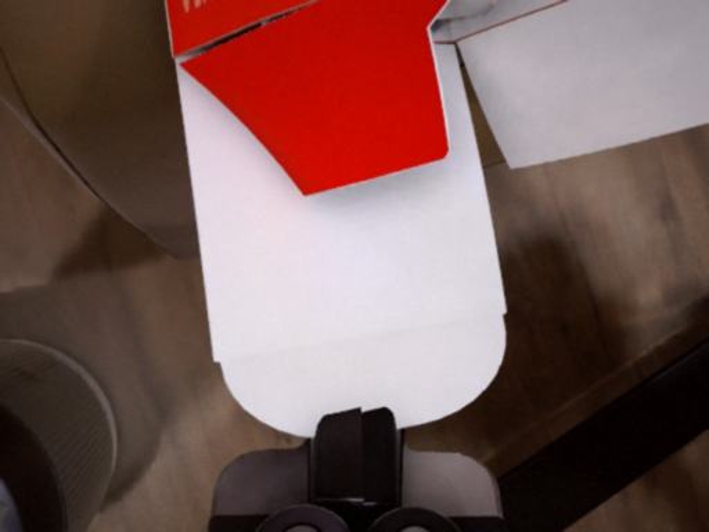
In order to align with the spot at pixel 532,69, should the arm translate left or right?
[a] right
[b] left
a
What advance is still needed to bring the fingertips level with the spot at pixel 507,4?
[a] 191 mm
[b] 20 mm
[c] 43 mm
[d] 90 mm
b
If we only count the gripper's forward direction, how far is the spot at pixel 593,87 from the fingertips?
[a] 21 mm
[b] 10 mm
b
